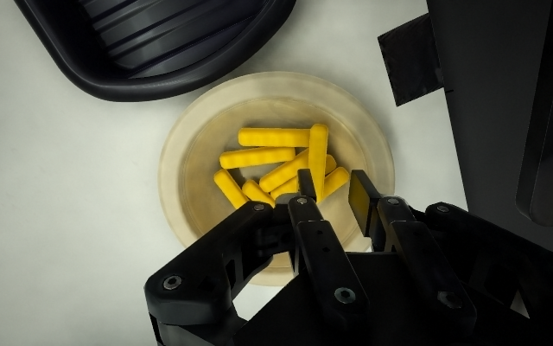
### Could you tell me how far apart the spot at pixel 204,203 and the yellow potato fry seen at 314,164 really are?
0.090 m or so.

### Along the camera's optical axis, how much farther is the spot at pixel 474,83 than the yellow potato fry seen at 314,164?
The spot at pixel 474,83 sits 0.754 m further back.

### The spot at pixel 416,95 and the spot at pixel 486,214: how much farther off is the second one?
About 0.935 m further away.

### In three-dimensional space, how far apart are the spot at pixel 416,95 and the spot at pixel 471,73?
~0.939 m

